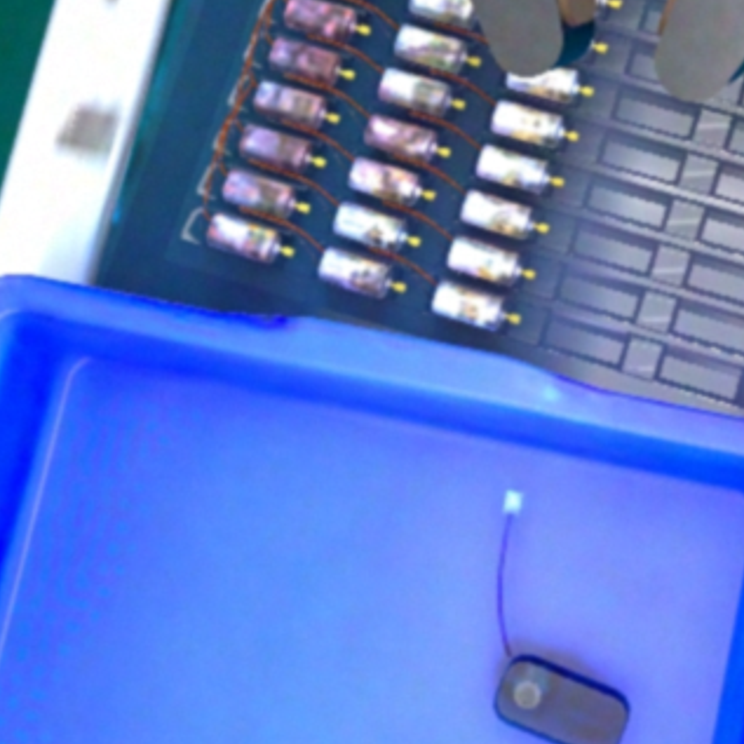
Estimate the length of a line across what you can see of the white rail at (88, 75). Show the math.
Physical span ≈ 4.4 cm
Endpoints: (38, 61), (147, 92)
Span in the image = √((147 − 38)² + (92 − 61)²) = 113 px
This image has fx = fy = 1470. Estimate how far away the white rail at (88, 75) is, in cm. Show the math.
Distance from the camera = focal length × physical span / span in the image = 1470 × 4.4 / 113 = 57.2 cm
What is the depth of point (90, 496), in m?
0.520
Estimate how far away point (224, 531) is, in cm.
51.5
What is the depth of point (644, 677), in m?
0.501
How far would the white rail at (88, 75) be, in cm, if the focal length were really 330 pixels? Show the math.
Distance from the camera = focal length × physical span / span in the image = 330 × 4.4 / 113 = 12.8 cm
